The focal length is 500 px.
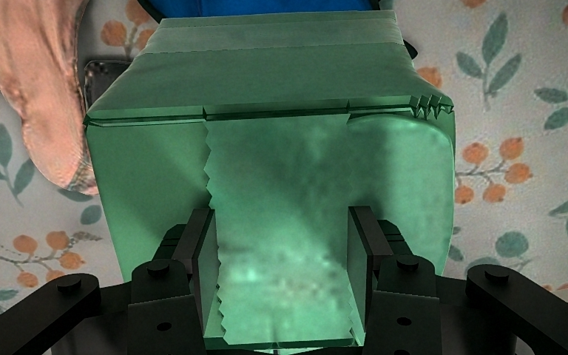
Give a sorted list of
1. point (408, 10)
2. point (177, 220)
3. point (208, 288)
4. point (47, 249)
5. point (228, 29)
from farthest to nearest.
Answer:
point (47, 249)
point (408, 10)
point (228, 29)
point (177, 220)
point (208, 288)

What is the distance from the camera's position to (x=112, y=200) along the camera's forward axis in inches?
6.13

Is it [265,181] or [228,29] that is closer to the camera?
[265,181]

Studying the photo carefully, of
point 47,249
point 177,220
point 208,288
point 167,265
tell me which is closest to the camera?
point 167,265

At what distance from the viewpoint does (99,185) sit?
0.506 ft

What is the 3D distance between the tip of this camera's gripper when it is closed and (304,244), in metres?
0.007

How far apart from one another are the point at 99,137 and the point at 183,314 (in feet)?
0.263

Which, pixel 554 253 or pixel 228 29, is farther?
pixel 554 253

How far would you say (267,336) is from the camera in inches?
6.57

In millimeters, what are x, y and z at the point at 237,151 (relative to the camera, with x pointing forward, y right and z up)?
(147, -14, 8)

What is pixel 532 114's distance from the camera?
43.3 centimetres

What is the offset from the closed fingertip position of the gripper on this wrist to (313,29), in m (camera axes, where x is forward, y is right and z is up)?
(0.077, 0.014, 0.089)

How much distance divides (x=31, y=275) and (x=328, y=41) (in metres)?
0.426

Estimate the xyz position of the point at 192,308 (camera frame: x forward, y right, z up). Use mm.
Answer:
(90, -16, -24)

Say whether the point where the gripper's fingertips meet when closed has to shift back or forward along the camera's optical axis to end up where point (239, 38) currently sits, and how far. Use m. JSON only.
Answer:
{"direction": "forward", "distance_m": 0.063}

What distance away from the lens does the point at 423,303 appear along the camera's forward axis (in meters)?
0.090

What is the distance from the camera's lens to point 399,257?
115 mm

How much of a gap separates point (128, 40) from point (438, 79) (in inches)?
10.13

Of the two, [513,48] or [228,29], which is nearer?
[228,29]

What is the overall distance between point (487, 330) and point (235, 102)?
89mm

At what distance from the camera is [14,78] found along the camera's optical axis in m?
0.404

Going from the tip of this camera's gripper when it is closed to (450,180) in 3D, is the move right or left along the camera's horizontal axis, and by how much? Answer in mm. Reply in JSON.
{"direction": "right", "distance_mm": 51}

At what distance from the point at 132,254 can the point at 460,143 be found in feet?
1.158

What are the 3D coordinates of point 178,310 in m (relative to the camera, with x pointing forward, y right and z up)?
(0.090, -0.019, -0.024)

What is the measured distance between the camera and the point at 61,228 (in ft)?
1.551

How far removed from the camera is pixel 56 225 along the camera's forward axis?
471mm

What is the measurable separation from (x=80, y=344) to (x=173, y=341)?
0.122 feet
